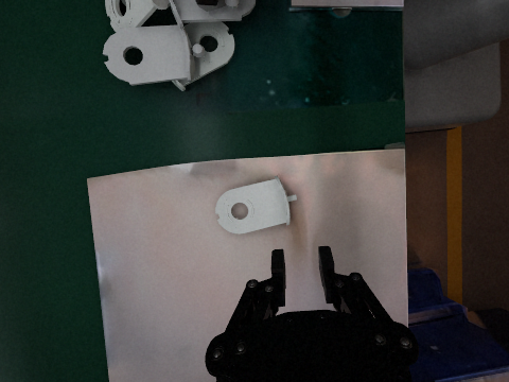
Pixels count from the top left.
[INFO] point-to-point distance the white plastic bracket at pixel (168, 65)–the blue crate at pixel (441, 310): 1255 mm.
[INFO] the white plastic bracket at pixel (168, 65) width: 56 mm.
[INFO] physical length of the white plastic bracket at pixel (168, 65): 95 mm.
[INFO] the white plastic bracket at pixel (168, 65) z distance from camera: 272 mm.
